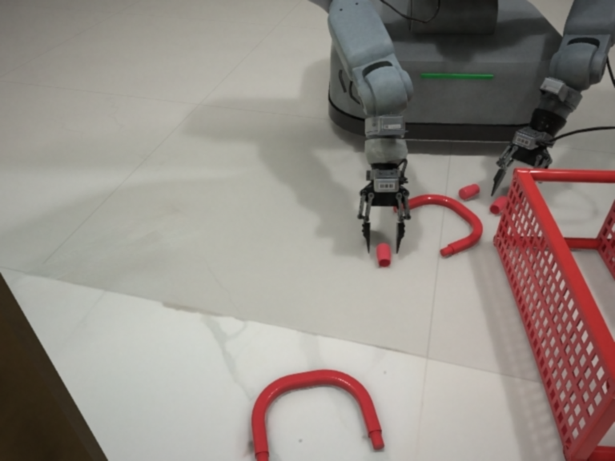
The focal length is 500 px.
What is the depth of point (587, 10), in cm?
102.0
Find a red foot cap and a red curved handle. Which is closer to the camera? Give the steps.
Red foot cap: at (383, 248), depth ≈ 95.1 cm
Red curved handle: at (258, 408), depth ≈ 70.8 cm
Depths: 70.8 < 95.1
Closer: red curved handle
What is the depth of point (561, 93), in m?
0.957
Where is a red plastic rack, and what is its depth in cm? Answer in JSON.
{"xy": [570, 269], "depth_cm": 68.9}
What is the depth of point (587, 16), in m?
1.014
